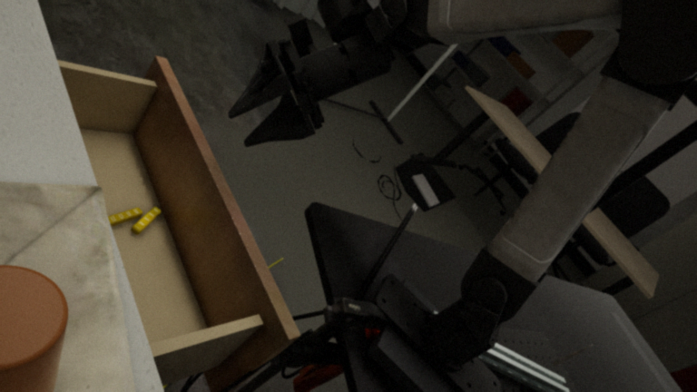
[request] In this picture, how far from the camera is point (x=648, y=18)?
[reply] Point (x=648, y=18) is at a depth of 33.1 centimeters.
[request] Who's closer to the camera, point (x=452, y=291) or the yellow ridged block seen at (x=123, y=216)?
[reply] Of point (x=452, y=291) and the yellow ridged block seen at (x=123, y=216), the one in front from the camera's view is the yellow ridged block seen at (x=123, y=216).
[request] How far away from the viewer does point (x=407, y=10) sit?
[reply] The camera sees point (x=407, y=10) at a depth of 45.9 centimeters.
